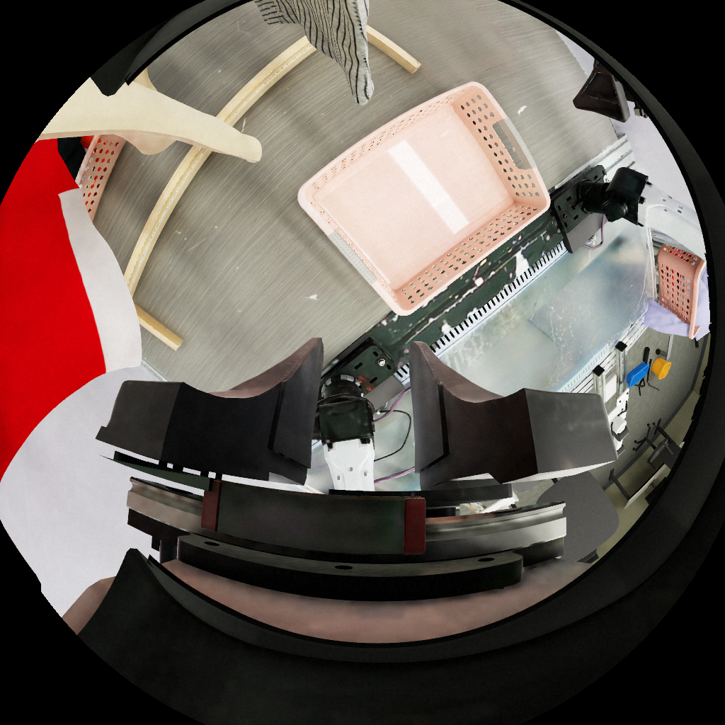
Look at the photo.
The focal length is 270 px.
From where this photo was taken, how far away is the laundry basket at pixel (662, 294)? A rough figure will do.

46cm

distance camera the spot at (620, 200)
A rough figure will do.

23cm

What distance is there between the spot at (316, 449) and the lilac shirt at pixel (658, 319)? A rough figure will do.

108cm

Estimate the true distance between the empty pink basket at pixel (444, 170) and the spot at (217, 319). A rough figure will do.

43cm

